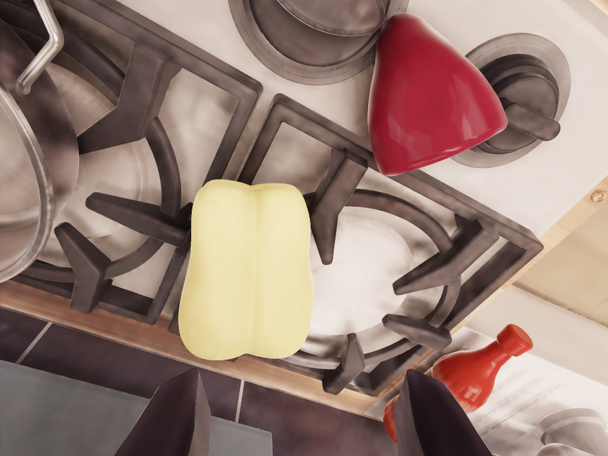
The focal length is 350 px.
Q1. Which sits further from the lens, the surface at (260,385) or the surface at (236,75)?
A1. The surface at (260,385).

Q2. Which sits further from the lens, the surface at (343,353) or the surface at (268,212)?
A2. The surface at (343,353).

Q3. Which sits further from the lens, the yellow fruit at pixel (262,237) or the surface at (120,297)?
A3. The surface at (120,297).

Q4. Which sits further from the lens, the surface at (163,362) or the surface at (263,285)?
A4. The surface at (163,362).

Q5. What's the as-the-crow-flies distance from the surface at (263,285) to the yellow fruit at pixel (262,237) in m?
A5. 0.014 meters.

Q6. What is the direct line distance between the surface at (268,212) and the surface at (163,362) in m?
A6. 0.175 meters.

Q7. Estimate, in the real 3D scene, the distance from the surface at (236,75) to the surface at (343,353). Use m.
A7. 0.146 meters.

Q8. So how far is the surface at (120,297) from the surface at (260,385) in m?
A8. 0.121 meters.

